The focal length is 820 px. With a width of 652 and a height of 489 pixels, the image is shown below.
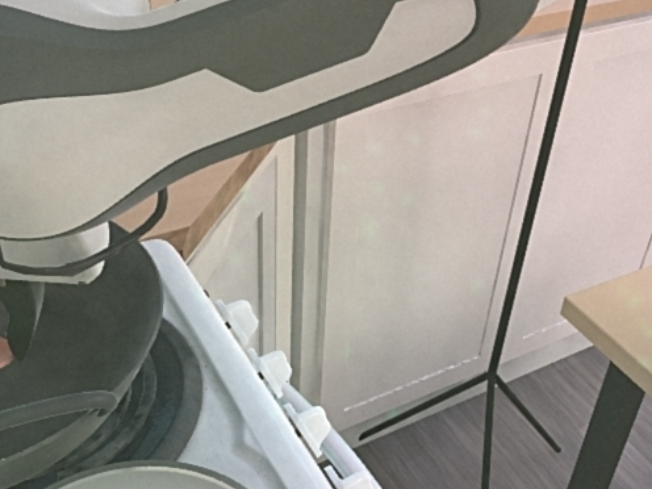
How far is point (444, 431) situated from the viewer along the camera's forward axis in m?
1.754

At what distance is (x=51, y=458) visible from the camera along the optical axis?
485 mm

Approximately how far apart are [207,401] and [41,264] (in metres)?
0.189

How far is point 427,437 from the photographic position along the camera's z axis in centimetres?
174.1

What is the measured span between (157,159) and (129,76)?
1.43 inches

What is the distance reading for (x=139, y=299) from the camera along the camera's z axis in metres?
0.587

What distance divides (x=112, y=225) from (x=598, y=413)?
78.6cm

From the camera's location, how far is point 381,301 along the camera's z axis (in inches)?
57.56

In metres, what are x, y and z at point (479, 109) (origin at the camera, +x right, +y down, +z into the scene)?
(0.245, -0.215, 1.308)

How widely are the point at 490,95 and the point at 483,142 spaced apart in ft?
0.287

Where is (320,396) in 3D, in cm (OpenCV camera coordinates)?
(-1.1, 28.1, 152.3)

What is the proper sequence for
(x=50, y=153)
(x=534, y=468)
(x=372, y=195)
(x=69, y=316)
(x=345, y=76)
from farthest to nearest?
(x=534, y=468), (x=372, y=195), (x=69, y=316), (x=345, y=76), (x=50, y=153)

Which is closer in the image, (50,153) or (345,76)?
(50,153)

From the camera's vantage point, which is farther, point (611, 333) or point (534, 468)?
point (534, 468)

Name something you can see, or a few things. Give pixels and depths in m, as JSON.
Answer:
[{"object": "stove knob", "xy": [280, 370], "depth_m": 0.708}]

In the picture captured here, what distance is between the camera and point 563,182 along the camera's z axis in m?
1.518

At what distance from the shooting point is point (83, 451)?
0.553 m

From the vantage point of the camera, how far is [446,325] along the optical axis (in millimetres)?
1604
